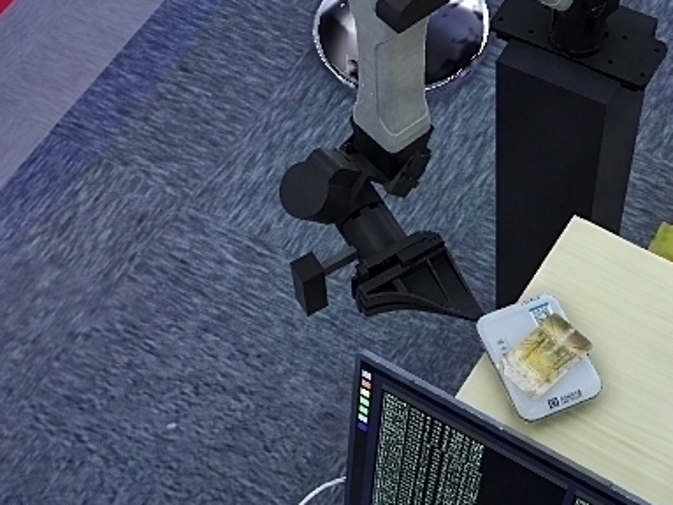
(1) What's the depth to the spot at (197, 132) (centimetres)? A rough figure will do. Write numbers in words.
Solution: two hundred twenty-six centimetres
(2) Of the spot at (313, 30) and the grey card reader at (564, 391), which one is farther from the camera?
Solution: the spot at (313, 30)
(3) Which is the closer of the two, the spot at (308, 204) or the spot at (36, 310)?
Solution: the spot at (308, 204)
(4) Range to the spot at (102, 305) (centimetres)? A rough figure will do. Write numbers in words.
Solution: two hundred nine centimetres
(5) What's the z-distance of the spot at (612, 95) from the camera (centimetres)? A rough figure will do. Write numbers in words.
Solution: one hundred twenty-eight centimetres
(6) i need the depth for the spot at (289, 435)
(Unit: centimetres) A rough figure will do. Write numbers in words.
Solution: one hundred ninety-two centimetres
